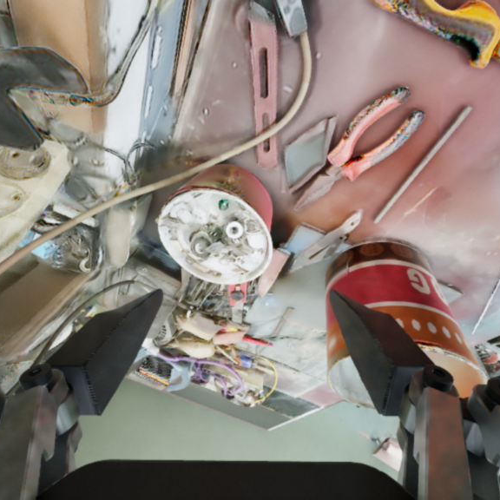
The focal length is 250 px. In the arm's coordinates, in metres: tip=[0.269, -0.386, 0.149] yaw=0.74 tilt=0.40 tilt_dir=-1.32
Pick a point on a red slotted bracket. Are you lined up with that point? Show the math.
Red slotted bracket: at (263, 21)
Going straight down, the gripper lands at: (285, 159)
Gap right in the picture ≈ -0.029 m
Gap up in the picture ≈ 0.120 m
Picture right, in the arm's axes = (cos(yaw), sin(yaw)) = (cos(0.74), sin(0.74)) = (0.738, 0.674)
Picture up, in the arm's axes = (-sin(yaw), cos(yaw)) = (-0.674, 0.738)
Move = gap right × picture right + gap up × picture up = -0.029 × (0.738, 0.674) + 0.120 × (-0.674, 0.738) = (-0.102, 0.069) m
Target = tip + move = (0.269, -0.386) + (-0.102, 0.069) = (0.167, -0.317) m
Length of the move = √((-0.102)² + 0.069²) = 0.123 m
Lined up (within 0.02 m)? 0.123 ≥ 0.02, so no
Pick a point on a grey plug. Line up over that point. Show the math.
Grey plug: at (294, 16)
Going straight down, the gripper lands at: (285, 159)
Gap right in the picture ≈ -0.001 m
Gap up in the picture ≈ 0.122 m
Picture right, in the arm's axes = (cos(yaw), sin(yaw)) = (cos(0.74), sin(0.74)) = (0.738, 0.674)
Picture up, in the arm's axes = (-sin(yaw), cos(yaw)) = (-0.674, 0.738)
Move = gap right × picture right + gap up × picture up = -0.001 × (0.738, 0.674) + 0.122 × (-0.674, 0.738) = (-0.083, 0.089) m
Target = tip + move = (0.269, -0.386) + (-0.083, 0.089) = (0.186, -0.297) m
Length of the move = √((-0.083)² + 0.089²) = 0.122 m
Lined up before the move (within 0.02 m)? 0.122 ≥ 0.02, so no
